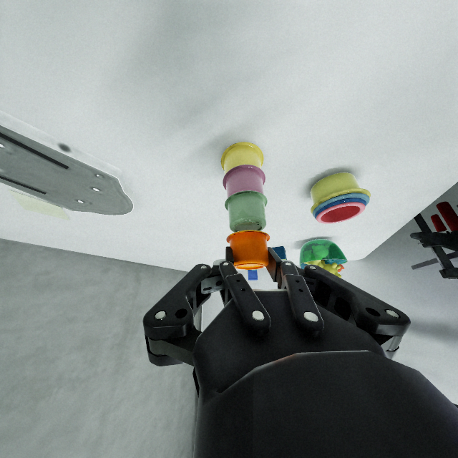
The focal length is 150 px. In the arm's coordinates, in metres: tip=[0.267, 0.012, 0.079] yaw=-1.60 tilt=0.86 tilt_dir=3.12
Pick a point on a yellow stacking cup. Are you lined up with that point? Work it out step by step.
Yellow stacking cup: at (247, 153)
Spot straight below the gripper: (246, 229)
Offset right in the picture ≈ 0.002 m
Offset up in the picture ≈ 0.033 m
Picture right, in the arm's axes = (cos(yaw), sin(yaw)) = (cos(-1.60), sin(-1.60)) = (-0.029, -1.000)
Picture up, in the arm's axes = (-sin(yaw), cos(yaw)) = (1.000, -0.029)
Move = offset right * picture right + offset up * picture up = 0.002 * (-0.029, -1.000) + 0.033 * (1.000, -0.029) = (0.033, -0.003) m
Target = tip + move = (0.267, 0.012) + (0.033, -0.003) = (0.300, 0.009) m
Length of the move = sqrt(0.033^2 + (-0.003)^2) = 0.033 m
Lined up (within 0.02 m)? 0.033 >= 0.02, so no
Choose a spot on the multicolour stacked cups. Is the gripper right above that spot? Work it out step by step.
Multicolour stacked cups: at (328, 184)
Spot straight below the gripper: (246, 229)
Offset right in the picture ≈ 0.147 m
Offset up in the picture ≈ -0.017 m (measured parallel to the ground, though from here the point appears above the landing spot)
Picture right, in the arm's axes = (cos(yaw), sin(yaw)) = (cos(-1.60), sin(-1.60)) = (-0.029, -1.000)
Picture up, in the arm's axes = (-sin(yaw), cos(yaw)) = (1.000, -0.029)
Move = offset right * picture right + offset up * picture up = 0.147 * (-0.029, -1.000) + (-0.017) * (1.000, -0.029) = (-0.021, -0.147) m
Target = tip + move = (0.267, 0.012) + (-0.021, -0.147) = (0.246, -0.135) m
Length of the move = sqrt((-0.021)^2 + (-0.147)^2) = 0.148 m
Lined up (within 0.02 m)? 0.148 >= 0.02, so no
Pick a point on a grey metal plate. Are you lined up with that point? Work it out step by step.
Grey metal plate: at (86, 182)
Spot straight below the gripper: (246, 229)
Offset right in the picture ≈ -0.253 m
Offset up in the picture ≈ -0.031 m (measured parallel to the ground, though from here the point appears above the landing spot)
Picture right, in the arm's axes = (cos(yaw), sin(yaw)) = (cos(-1.60), sin(-1.60)) = (-0.029, -1.000)
Picture up, in the arm's axes = (-sin(yaw), cos(yaw)) = (1.000, -0.029)
Move = offset right * picture right + offset up * picture up = -0.253 * (-0.029, -1.000) + (-0.031) * (1.000, -0.029) = (-0.024, 0.254) m
Target = tip + move = (0.267, 0.012) + (-0.024, 0.254) = (0.243, 0.266) m
Length of the move = sqrt((-0.024)^2 + 0.254^2) = 0.255 m
Lined up (within 0.02 m)? 0.255 >= 0.02, so no
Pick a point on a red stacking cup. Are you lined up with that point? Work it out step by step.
Red stacking cup: at (337, 215)
Spot straight below the gripper: (246, 229)
Offset right in the picture ≈ 0.188 m
Offset up in the picture ≈ -0.064 m (measured parallel to the ground, though from here the point appears above the landing spot)
Picture right, in the arm's axes = (cos(yaw), sin(yaw)) = (cos(-1.60), sin(-1.60)) = (-0.029, -1.000)
Picture up, in the arm's axes = (-sin(yaw), cos(yaw)) = (1.000, -0.029)
Move = offset right * picture right + offset up * picture up = 0.188 * (-0.029, -1.000) + (-0.064) * (1.000, -0.029) = (-0.069, -0.186) m
Target = tip + move = (0.267, 0.012) + (-0.069, -0.186) = (0.198, -0.174) m
Length of the move = sqrt((-0.069)^2 + (-0.186)^2) = 0.198 m
Lined up (within 0.02 m)? 0.198 >= 0.02, so no
